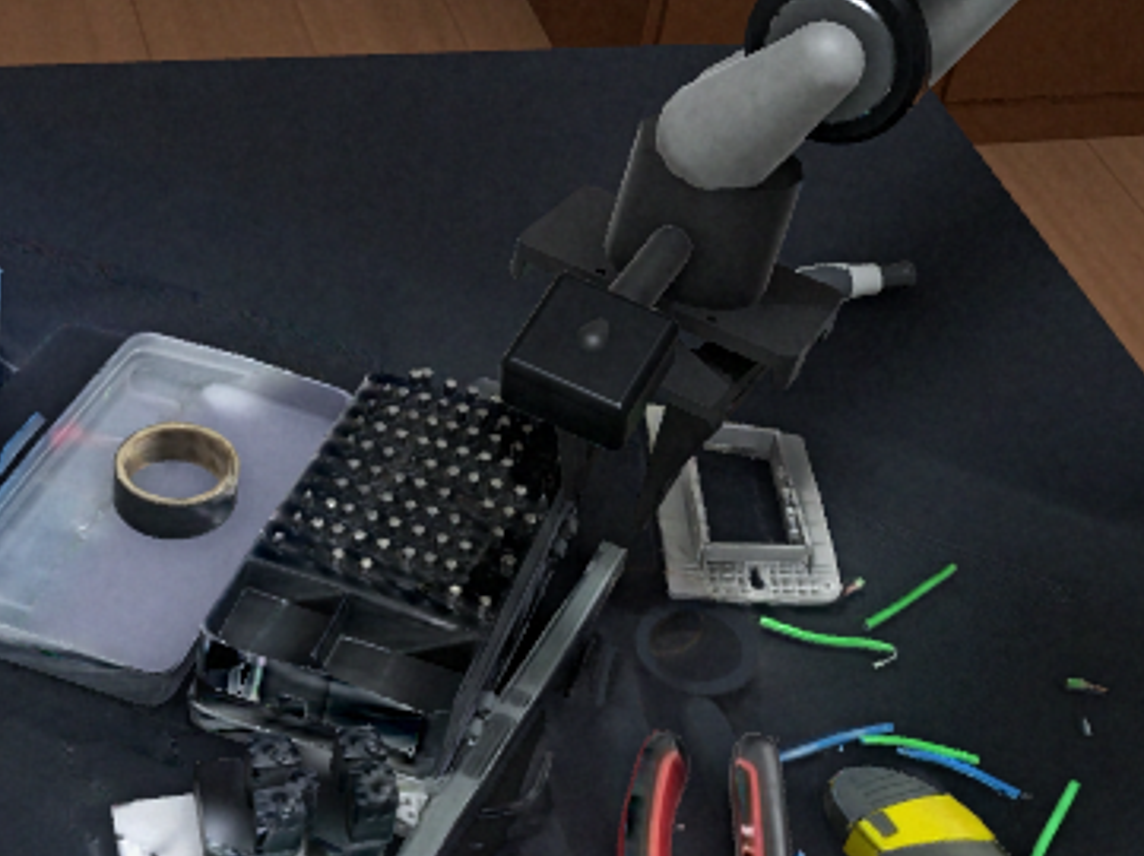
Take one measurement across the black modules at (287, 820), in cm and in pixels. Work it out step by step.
Real span ≈ 9.7 cm
Endpoints: (114, 835), (424, 809)
Span in the image = √((424 - 114)² + (835 - 809)²) = 311 px
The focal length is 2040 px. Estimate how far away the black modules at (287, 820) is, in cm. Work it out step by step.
Depth = focal length · real span / span in the image = 2040 · 9.7 / 311 = 63.6 cm
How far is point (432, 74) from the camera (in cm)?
101.6
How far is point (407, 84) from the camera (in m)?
1.005
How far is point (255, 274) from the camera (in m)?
0.871
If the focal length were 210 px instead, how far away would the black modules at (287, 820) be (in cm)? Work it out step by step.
Depth = focal length · real span / span in the image = 210 · 9.7 / 311 = 6.5 cm
